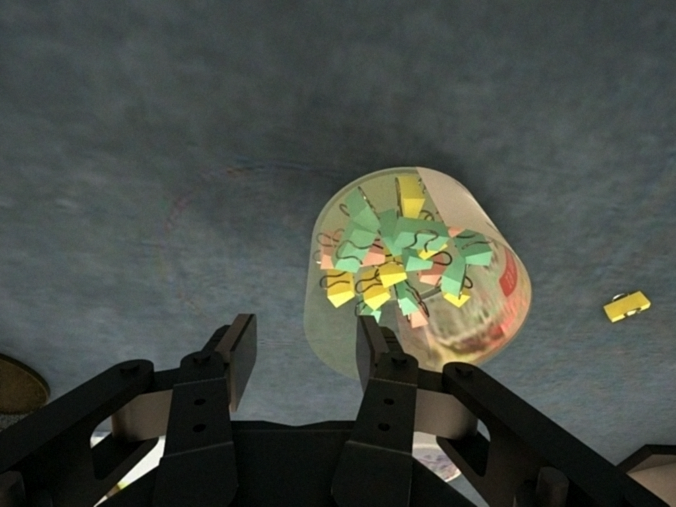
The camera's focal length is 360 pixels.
- Looking at this photo, is the point at <365, 306> or the point at <459, 467> farther from where the picture was taken?
A. the point at <365, 306> B. the point at <459, 467>
- A
- Looking at this photo, is the point at <583, 495> or the point at <237, 404> farther from where the picture was taken?
A. the point at <237, 404> B. the point at <583, 495>
- A
- Looking at this photo, is the binder clip @ <629, 302> or the point at <351, 281> farther from where the picture was taken?
A. the binder clip @ <629, 302> B. the point at <351, 281>
- A
- Looking at this photo, is the point at <304, 480> or the point at <457, 188> farther from where the picture was taken?
A. the point at <457, 188> B. the point at <304, 480>
- A
- Report the point-to-point distance between the point at <365, 306> and the binder clip @ <629, 302>.
A. 16.4 cm B. 9.1 cm
- A
